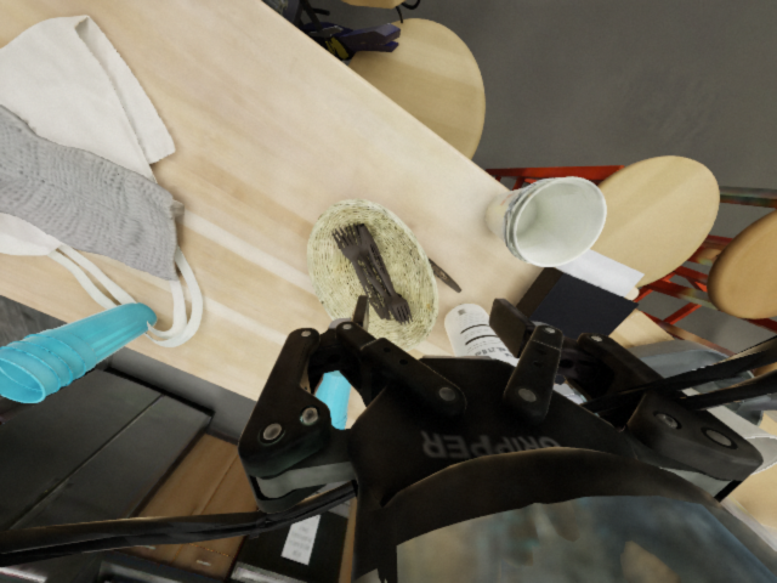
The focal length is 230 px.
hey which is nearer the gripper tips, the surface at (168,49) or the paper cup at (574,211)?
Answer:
the paper cup at (574,211)
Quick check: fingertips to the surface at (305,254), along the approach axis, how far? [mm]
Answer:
192 millimeters
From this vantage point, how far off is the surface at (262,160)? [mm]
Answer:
298 millimeters
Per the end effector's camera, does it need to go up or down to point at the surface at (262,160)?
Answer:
up
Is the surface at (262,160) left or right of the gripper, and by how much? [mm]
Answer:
left: 195 millimeters
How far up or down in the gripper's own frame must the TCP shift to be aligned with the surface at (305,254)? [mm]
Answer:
down: 14 millimeters
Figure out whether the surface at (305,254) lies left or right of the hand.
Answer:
left
